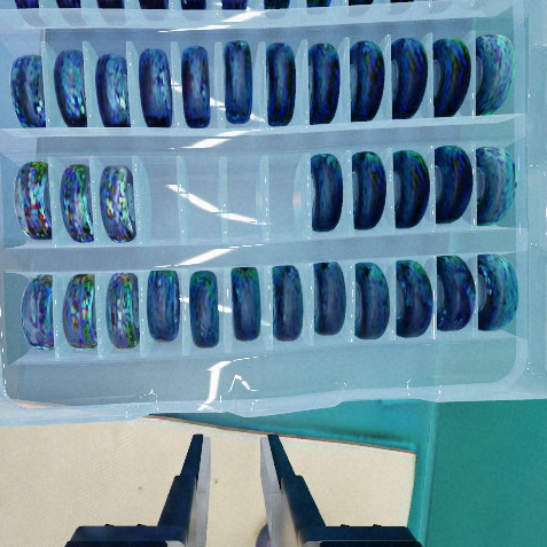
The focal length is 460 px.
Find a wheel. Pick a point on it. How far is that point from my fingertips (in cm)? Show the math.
Where the fingertips would meet: pixel (235, 456), depth ≈ 19.5 cm
Wheel: pixel (492, 292), depth ≈ 24.5 cm
Ahead = object depth − fingertip depth = 24.5 − 19.5 = 5.0 cm
Right of the fingertips ≈ 13.8 cm
Down from the fingertips ≈ -6.7 cm
Total distance = √(ahead² + right² + down²) = √(5.0² + 13.8² + (-6.7)²) = 16.1 cm
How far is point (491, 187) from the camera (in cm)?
24.3
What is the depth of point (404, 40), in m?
0.246
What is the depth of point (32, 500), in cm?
28.3
